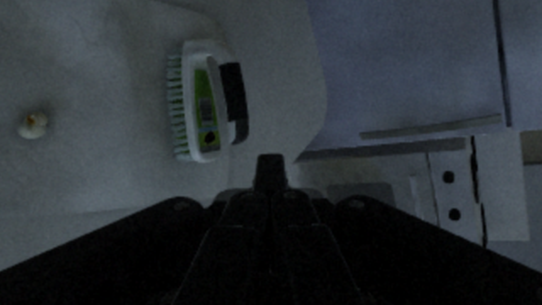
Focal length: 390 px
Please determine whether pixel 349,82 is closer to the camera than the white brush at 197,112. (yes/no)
No
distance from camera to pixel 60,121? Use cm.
25.4 centimeters
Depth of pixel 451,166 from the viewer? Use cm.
131.0 centimeters
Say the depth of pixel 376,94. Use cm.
125.9 centimeters
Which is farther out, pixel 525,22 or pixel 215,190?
Pixel 525,22
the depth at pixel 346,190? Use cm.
152.6 centimeters
